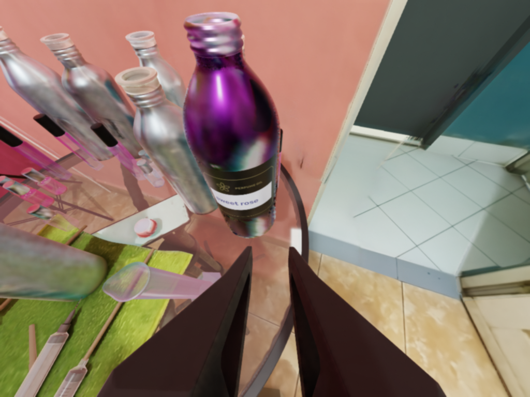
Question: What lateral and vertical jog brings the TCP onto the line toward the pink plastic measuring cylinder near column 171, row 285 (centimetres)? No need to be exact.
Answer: left: 8, down: 5

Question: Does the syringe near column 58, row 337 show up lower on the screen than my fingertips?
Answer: yes

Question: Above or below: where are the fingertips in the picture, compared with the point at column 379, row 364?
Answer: above

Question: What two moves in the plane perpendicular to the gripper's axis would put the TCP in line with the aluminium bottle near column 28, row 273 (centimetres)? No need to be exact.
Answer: left: 25, down: 7

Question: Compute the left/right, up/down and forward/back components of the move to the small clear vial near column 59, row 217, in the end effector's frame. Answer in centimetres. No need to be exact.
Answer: left: 34, down: 7, forward: 14

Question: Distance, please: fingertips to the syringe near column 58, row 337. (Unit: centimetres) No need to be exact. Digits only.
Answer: 31

